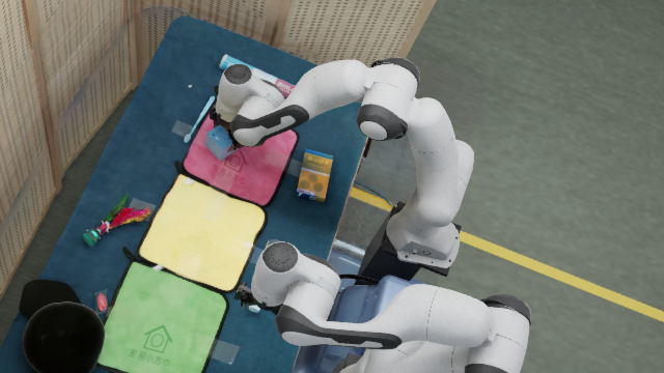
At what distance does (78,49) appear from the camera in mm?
2656

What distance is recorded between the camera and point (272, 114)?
2072 millimetres

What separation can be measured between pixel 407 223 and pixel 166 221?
2.210 feet

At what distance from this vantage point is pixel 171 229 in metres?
2.333

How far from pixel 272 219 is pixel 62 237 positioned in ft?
1.898

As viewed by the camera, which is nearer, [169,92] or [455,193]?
[455,193]

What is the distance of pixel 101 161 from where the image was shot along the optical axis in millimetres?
2391

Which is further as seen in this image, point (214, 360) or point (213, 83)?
point (213, 83)

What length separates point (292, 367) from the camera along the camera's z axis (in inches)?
87.97

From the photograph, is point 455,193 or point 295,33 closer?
point 455,193

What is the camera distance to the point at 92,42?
2.741 metres

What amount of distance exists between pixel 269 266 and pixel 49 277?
0.820m

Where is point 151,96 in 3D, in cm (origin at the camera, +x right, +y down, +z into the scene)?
(-54.1, -27.0, 251.7)

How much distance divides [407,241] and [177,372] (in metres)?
0.724

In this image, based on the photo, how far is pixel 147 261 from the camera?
227.4 centimetres

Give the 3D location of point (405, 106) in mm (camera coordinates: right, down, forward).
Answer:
(170, -187, 1942)

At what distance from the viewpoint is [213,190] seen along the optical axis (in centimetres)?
241.7

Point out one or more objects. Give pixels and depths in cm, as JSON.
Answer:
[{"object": "colourful feather shuttlecock", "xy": [140, 214], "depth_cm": 231.4}, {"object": "black cap", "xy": [60, 325], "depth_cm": 202.9}, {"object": "small red wrapped candy", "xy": [102, 294], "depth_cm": 220.5}, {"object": "yellow towel", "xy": [217, 241], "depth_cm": 234.4}]
